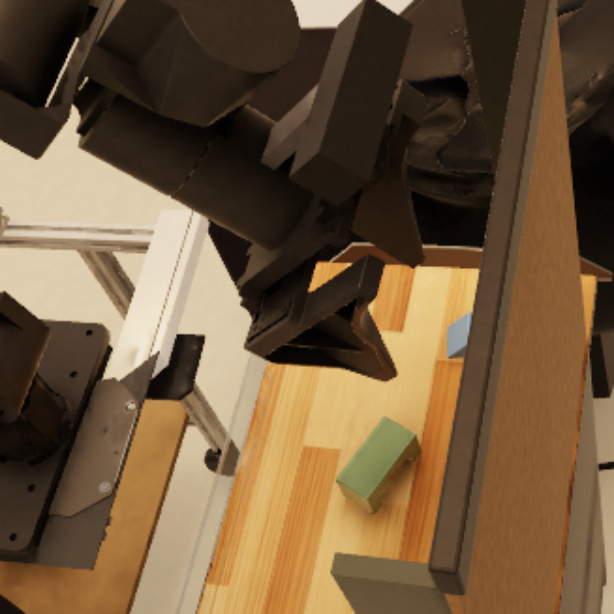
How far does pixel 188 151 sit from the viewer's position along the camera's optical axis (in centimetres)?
52.7

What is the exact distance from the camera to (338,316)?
0.549 meters

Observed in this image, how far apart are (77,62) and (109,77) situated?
0.036 meters

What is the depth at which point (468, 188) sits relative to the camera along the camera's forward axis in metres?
1.066

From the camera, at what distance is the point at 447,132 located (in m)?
1.023

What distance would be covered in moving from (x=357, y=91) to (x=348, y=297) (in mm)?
93

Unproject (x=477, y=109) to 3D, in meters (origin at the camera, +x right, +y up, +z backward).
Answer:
(0.147, 0.169, -0.991)

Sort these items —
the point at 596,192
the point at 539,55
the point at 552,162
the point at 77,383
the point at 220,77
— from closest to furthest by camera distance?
the point at 220,77 → the point at 539,55 → the point at 552,162 → the point at 77,383 → the point at 596,192

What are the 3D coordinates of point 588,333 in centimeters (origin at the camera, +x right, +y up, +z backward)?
(21.5, -2.0, -87.6)

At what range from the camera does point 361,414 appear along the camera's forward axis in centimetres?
88.5

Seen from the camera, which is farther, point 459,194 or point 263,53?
point 459,194

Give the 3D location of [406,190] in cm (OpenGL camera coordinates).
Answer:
(5.3, 6.2, -61.7)

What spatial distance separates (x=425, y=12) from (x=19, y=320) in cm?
51.9

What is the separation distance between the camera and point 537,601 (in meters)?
0.672

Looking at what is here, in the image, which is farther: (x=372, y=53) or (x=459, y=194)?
(x=459, y=194)

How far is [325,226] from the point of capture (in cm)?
53.1

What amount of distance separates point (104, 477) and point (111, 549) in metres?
0.429

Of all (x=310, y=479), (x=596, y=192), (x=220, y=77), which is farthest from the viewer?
(x=596, y=192)

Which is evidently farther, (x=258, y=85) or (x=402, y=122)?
(x=402, y=122)

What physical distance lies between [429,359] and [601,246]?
31.9 centimetres

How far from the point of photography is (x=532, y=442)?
0.605 meters

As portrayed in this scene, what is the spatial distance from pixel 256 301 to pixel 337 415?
12.66 inches

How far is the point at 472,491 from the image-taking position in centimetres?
42.2
